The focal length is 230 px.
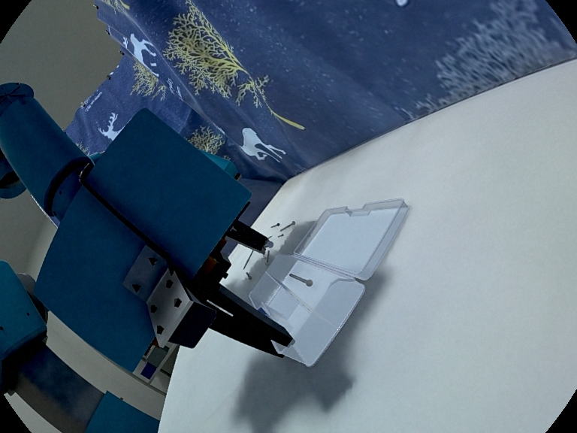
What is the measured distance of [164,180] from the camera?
107 millimetres

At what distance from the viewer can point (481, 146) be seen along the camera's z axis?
119 mm

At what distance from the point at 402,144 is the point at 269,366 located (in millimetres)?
264

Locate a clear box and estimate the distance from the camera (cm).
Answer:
[306, 322], 12.9 cm

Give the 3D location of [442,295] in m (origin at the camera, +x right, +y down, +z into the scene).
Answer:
(0.075, 0.038, 0.091)

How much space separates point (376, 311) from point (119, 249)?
0.15 m

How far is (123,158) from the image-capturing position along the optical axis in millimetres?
99

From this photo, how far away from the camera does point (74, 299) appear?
8.6 centimetres

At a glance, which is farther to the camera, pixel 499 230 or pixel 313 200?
pixel 313 200

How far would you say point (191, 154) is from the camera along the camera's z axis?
4.42 inches

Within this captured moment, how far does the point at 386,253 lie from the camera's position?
15.0cm

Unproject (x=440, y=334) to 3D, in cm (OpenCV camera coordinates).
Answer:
(6.7, 5.2, 7.7)

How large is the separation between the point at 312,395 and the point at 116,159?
0.17 m

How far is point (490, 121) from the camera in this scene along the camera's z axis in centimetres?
11.9

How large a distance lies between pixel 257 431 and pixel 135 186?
177 millimetres

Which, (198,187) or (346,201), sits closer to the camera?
(198,187)

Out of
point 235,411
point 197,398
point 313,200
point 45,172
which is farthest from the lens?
point 313,200

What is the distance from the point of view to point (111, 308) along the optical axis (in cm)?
9.5
